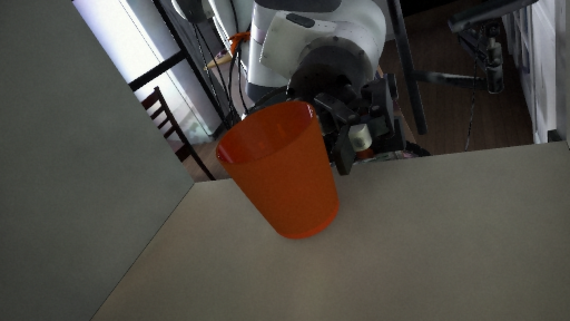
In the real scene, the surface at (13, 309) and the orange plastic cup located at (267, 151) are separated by twenty-one centimetres, point to point.
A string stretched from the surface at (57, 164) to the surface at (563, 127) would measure one hundred nine centimetres.
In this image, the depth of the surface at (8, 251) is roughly twenty-six centimetres.
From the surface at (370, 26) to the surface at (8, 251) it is forty-one centimetres.
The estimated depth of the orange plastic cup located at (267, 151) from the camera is thirty centimetres.
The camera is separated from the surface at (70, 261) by twenty-nine centimetres.
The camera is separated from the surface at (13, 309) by twenty-six centimetres.
